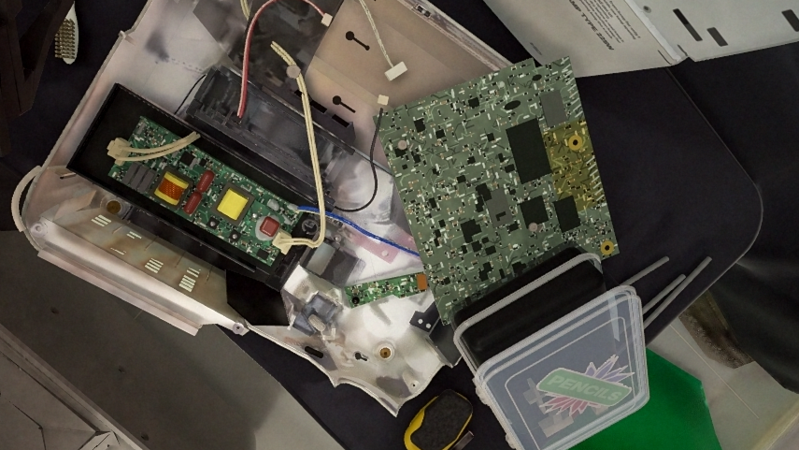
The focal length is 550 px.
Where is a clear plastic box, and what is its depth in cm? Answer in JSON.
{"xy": [541, 314], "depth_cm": 33.0}
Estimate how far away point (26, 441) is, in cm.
43.5
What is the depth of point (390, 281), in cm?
42.9
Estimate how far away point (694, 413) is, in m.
0.792
